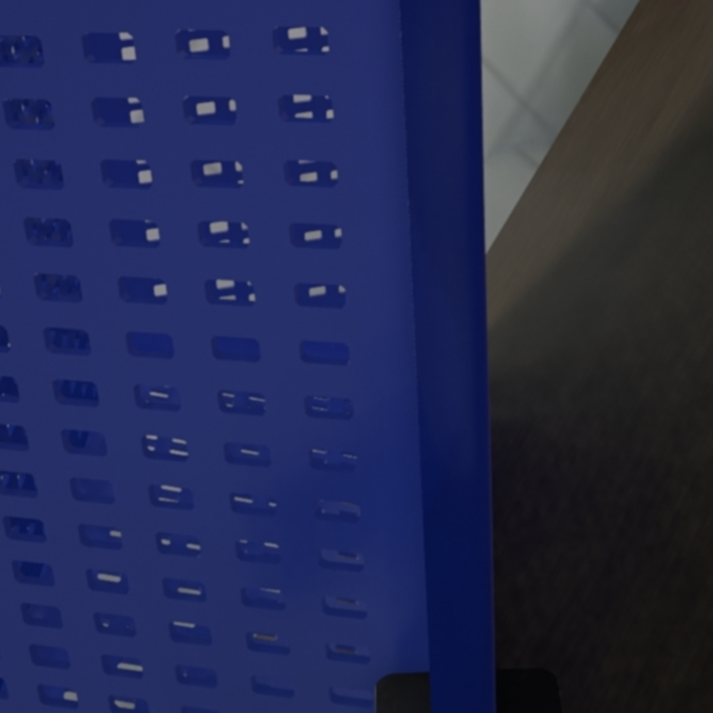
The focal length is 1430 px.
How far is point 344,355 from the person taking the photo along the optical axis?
498mm

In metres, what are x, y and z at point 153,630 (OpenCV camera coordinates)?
(-0.026, 0.035, 0.183)

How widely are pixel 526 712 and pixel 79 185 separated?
0.078 meters

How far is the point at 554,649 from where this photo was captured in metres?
0.361

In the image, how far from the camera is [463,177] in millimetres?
127

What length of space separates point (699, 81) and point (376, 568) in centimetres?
38.4

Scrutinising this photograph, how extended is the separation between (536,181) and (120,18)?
1.473 feet

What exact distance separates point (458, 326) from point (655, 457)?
25.8 cm

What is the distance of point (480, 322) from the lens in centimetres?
13.3

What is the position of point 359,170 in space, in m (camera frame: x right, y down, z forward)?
(0.000, -0.019, 0.147)

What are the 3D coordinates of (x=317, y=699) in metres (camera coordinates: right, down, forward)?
(-0.005, 0.043, 0.181)

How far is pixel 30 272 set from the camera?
0.536 ft

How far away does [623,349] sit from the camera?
16.97 inches

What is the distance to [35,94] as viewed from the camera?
0.153 metres

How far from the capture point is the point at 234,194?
0.152 m

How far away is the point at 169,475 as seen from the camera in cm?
17.1

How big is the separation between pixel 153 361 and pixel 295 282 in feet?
0.069
